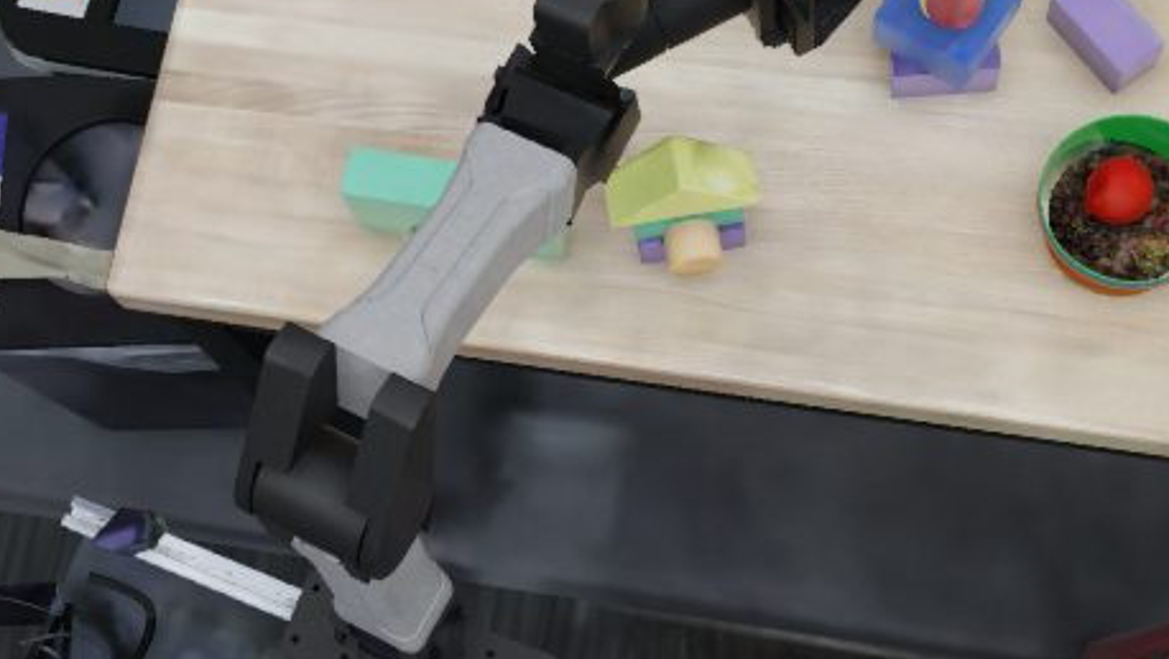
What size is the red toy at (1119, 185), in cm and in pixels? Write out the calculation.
True size ~ 4.6 cm
Endpoints: (1119, 155), (1119, 224)
Apparent size = 224 - 155 = 69 px
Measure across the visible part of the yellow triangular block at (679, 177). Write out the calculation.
True size ~ 5.6 cm
Endpoints: (672, 135), (686, 214)
Apparent size = sqrt((686 - 672)**2 + (214 - 135)**2) = 80 px
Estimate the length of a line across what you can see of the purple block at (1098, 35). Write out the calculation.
True size ~ 5.0 cm
Endpoints: (1077, 54), (1132, 5)
Apparent size = sqrt((1132 - 1077)**2 + (54 - 5)**2) = 74 px
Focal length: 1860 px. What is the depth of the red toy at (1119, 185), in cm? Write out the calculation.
Depth = focal length * true size / apparent size = 1860 * 4.6 / 69 = 124.0 cm
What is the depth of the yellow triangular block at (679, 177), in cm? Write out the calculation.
Depth = focal length * true size / apparent size = 1860 * 5.6 / 80 = 130.2 cm
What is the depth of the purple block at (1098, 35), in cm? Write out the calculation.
Depth = focal length * true size / apparent size = 1860 * 5.0 / 74 = 125.7 cm
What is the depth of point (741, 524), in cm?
227.4
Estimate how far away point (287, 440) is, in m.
0.972
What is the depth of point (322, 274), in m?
1.374
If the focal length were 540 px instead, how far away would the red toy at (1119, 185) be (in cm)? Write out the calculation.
Depth = focal length * true size / apparent size = 540 * 4.6 / 69 = 36.0 cm
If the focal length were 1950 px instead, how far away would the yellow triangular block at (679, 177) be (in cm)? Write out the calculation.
Depth = focal length * true size / apparent size = 1950 * 5.6 / 80 = 136.5 cm
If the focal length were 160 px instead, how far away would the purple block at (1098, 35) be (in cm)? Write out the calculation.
Depth = focal length * true size / apparent size = 160 * 5.0 / 74 = 10.8 cm
